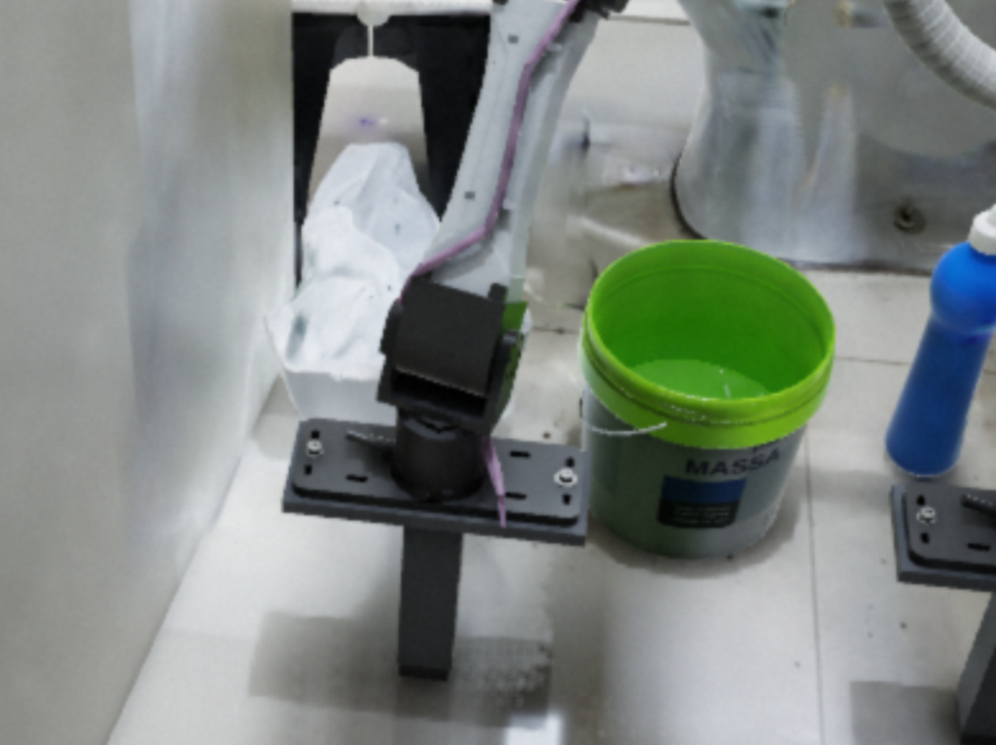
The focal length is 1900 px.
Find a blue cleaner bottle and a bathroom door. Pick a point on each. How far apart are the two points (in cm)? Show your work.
Blue cleaner bottle: pixel (969, 327), depth ≈ 147.0 cm
Bathroom door: pixel (24, 271), depth ≈ 107.2 cm
Offset across the image ≈ 67.6 cm
Depth offset = 147.0 − 107.2 = 39.8 cm
Total distance = √(offset across the image² + depth offset²) = √(67.6² + 39.8²) = 78.4 cm
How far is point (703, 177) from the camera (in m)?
1.817
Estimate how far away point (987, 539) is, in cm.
127.0
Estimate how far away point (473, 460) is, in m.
1.287
